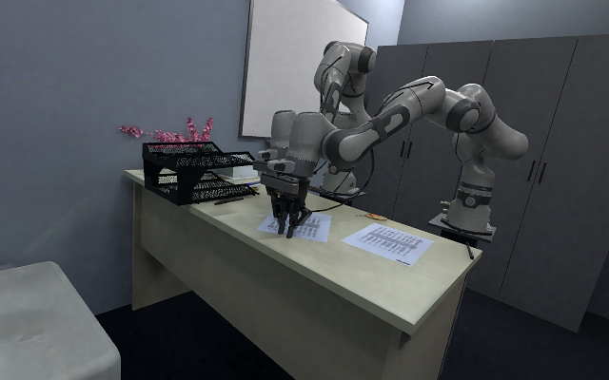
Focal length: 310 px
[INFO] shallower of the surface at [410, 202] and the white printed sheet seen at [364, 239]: the white printed sheet seen at [364, 239]
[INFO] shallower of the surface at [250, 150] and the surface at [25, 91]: the surface at [25, 91]
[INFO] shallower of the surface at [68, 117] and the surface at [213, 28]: the surface at [68, 117]
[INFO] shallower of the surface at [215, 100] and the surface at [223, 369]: the surface at [223, 369]
